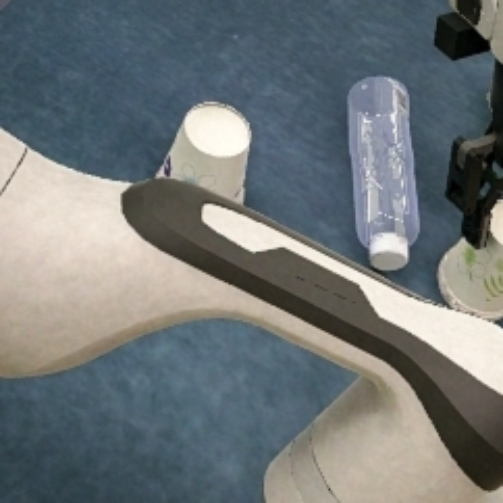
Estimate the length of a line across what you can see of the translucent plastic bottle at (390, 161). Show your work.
True size ≈ 5.4 cm
Opposite edges: (351, 165), (413, 160)
Apparent size = √((413 - 351)² + (165 - 160)²) = 62 px
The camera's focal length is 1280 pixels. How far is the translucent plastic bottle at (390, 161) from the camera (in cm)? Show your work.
Distance = focal length · true size / apparent size = 1280 · 5.4 / 62 = 111.5 cm
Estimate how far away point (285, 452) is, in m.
0.727
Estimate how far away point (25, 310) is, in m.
0.603
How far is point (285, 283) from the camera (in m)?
0.627
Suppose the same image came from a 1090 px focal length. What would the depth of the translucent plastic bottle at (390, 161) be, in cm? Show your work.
Distance = focal length · true size / apparent size = 1090 · 5.4 / 62 = 94.9 cm
